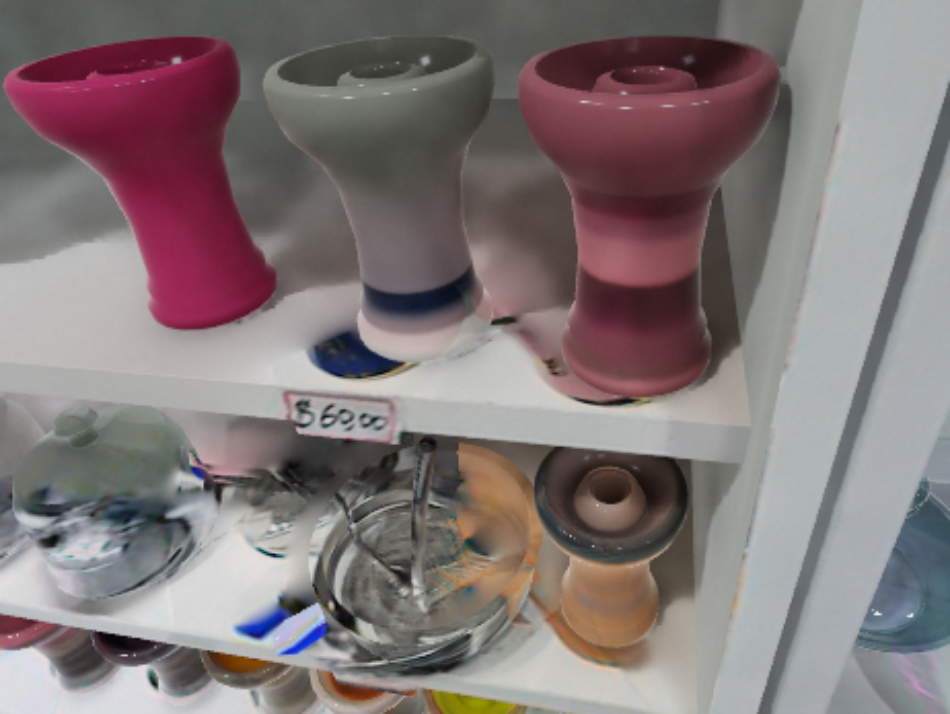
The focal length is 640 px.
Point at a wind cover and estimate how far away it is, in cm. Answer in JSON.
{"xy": [147, 503], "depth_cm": 29.4}
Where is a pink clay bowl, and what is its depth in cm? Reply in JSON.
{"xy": [593, 114], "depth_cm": 12.6}
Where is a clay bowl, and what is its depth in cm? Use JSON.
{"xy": [383, 91], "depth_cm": 14.1}
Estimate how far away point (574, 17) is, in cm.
37.9
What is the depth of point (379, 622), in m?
0.282
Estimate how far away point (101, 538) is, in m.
0.286
